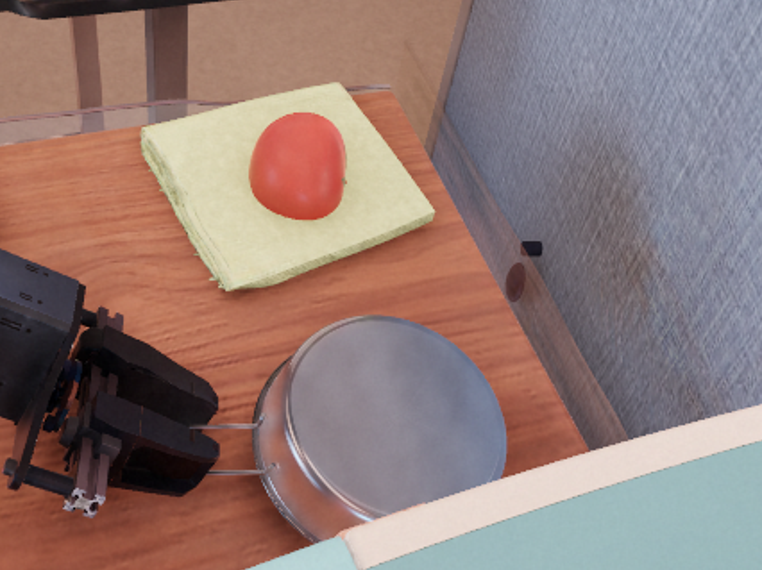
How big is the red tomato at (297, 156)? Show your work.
Real span: about 4.9 cm
Opposite edges: (297, 112), (297, 219)
Span in pixels = 219 - 112 = 107 px
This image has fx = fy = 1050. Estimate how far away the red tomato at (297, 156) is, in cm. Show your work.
Distance from the camera = focal length * real span / span in pixels = 1050 * 4.9 / 107 = 48.1 cm
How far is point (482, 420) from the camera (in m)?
0.40
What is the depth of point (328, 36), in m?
1.68
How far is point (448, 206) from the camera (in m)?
0.51
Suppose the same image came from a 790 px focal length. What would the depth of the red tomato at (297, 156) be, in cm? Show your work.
Distance from the camera = focal length * real span / span in pixels = 790 * 4.9 / 107 = 36.2 cm
